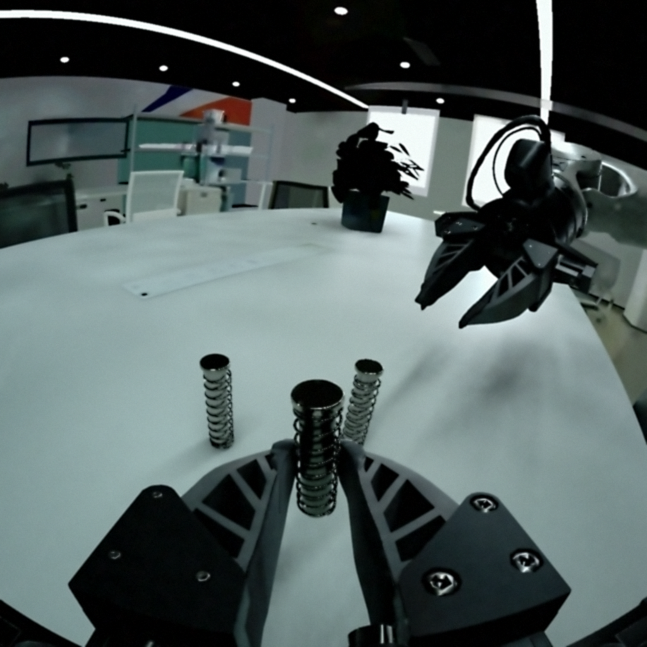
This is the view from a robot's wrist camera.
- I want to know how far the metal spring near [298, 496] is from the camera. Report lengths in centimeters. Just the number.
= 11.4
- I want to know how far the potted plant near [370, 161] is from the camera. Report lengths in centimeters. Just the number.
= 84.5
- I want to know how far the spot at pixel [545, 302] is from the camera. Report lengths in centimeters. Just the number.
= 60.5
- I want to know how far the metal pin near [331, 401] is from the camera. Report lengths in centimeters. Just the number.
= 9.4
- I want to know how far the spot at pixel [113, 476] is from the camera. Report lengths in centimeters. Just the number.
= 14.6
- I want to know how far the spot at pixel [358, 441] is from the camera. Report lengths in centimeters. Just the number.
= 19.9
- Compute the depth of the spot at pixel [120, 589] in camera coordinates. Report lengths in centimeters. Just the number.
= 2.8
